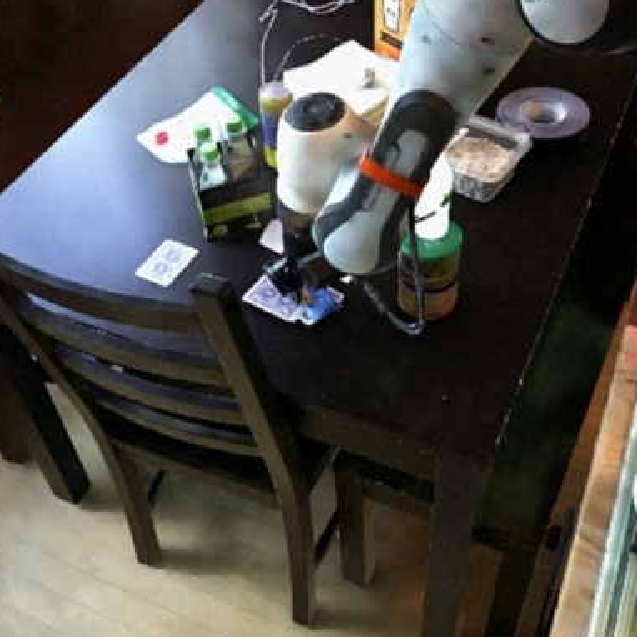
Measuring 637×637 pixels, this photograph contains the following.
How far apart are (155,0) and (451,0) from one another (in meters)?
2.166

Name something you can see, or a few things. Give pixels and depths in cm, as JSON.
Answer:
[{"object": "bottle carrier", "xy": [237, 199], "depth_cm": 132.3}, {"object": "black wooden chair", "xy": [159, 427], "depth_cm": 133.4}, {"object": "single playing card", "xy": [175, 260], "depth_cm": 134.1}, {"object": "green capped bottle", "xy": [235, 154], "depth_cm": 134.2}]

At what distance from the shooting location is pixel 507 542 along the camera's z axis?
4.427 ft

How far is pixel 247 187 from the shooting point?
131.4 centimetres

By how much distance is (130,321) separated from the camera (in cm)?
99.5

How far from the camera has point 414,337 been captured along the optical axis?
1.213 meters

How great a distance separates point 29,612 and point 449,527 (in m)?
0.989

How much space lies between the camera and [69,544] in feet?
6.035

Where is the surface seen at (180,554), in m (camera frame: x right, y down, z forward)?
(-0.295, 0.506, 1.811)

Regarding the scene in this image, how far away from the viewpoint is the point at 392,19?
1524 mm

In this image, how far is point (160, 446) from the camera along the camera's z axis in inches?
57.47

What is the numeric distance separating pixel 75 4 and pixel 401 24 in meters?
1.208

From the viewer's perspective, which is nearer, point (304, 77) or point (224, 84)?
point (304, 77)

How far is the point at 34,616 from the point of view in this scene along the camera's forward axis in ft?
5.689

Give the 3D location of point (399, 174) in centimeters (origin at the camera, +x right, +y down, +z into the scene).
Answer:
(7.9, -14.1, 83.4)

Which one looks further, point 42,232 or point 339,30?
point 339,30

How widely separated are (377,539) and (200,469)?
0.548m

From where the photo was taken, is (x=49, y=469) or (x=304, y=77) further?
(x=49, y=469)
